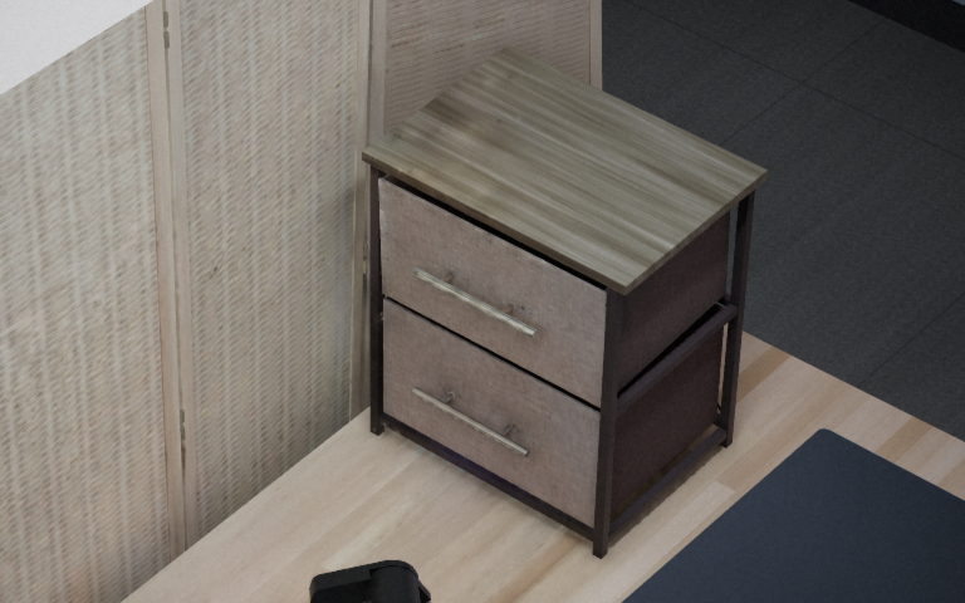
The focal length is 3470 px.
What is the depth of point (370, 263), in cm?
456.2
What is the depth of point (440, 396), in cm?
462.0
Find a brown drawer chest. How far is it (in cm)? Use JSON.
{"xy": [573, 200], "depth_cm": 438.4}
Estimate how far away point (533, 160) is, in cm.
444.6
